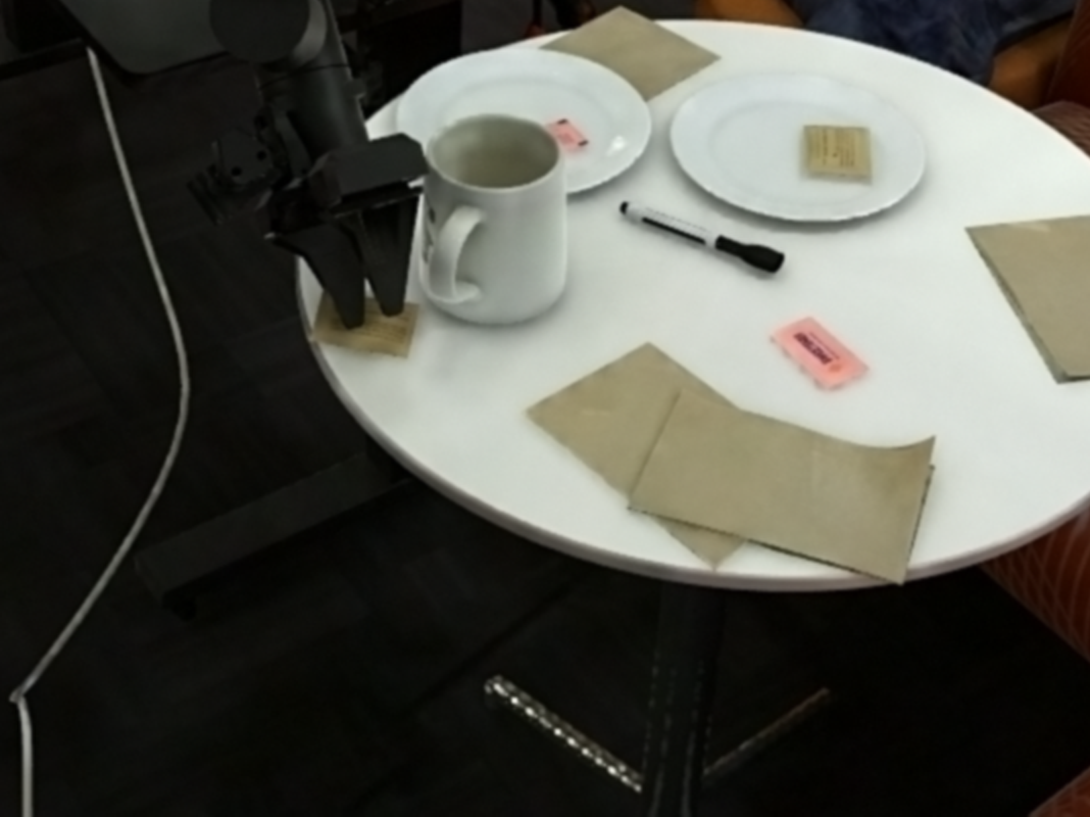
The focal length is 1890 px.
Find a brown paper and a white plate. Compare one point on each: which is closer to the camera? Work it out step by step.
Brown paper: at (773, 488), depth: about 112.2 cm
White plate: at (732, 124), depth: about 142.4 cm
Compare the depths: 112.2 < 142.4
Answer: brown paper
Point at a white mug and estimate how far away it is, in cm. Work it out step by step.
Position in the image: (496, 273)
Edges: (493, 114), (493, 323)
Span in the image = 323 - 114 = 209 px
Actual span: about 13.6 cm
Depth = focal length * actual span / span in the image = 1890 * 13.6 / 209 = 123.0 cm
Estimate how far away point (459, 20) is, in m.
1.685
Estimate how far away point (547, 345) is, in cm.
121.7
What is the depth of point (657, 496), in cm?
111.1
